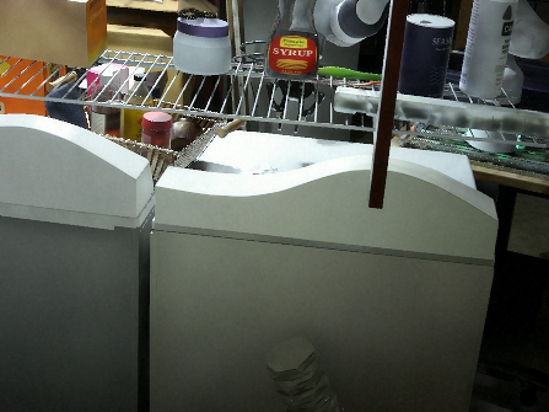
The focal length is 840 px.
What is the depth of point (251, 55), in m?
1.910
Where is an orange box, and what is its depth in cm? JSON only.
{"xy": [59, 33], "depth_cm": 145.2}
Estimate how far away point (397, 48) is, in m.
1.246
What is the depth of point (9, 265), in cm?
173.1
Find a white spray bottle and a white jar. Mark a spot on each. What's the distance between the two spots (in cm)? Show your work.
White spray bottle: pixel (475, 76), depth ~ 151.6 cm
White jar: pixel (203, 49), depth ~ 147.8 cm
Offset in the image plane ~ 49.0 cm
Depth offset = 151.6 - 147.8 = 3.8 cm
Distance = sqrt(offset in the image plane**2 + depth offset**2) = sqrt(49.0**2 + 3.8**2) = 49.1 cm
